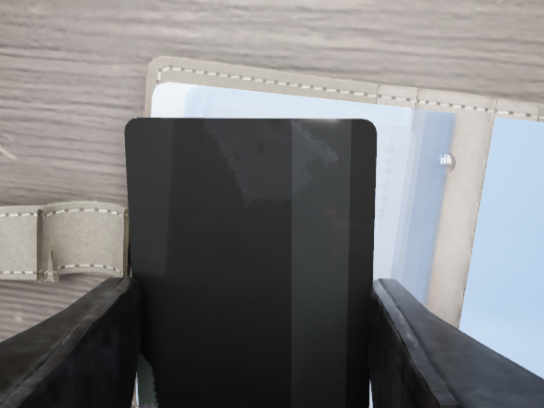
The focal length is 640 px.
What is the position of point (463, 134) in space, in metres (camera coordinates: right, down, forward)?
(0.048, -0.017, 0.160)

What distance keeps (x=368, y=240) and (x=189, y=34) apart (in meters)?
0.074

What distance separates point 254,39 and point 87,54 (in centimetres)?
4.6

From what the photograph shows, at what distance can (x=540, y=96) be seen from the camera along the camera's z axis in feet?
0.514

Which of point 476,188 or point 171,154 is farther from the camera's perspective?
point 476,188

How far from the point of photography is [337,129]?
0.134m

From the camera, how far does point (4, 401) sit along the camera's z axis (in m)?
0.087

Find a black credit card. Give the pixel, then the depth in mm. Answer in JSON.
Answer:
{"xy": [222, 247], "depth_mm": 141}

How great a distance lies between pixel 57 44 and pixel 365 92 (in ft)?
0.275

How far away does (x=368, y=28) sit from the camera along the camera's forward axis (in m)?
0.161

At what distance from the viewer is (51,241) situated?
0.578 feet

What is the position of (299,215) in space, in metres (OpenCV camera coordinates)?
(0.006, 0.002, 0.138)

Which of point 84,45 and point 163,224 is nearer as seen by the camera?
point 163,224

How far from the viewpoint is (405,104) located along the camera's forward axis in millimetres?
160

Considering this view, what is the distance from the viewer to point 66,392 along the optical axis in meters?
0.101

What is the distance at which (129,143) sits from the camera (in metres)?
0.139

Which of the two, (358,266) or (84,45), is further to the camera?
(84,45)

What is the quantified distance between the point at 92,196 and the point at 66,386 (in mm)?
88
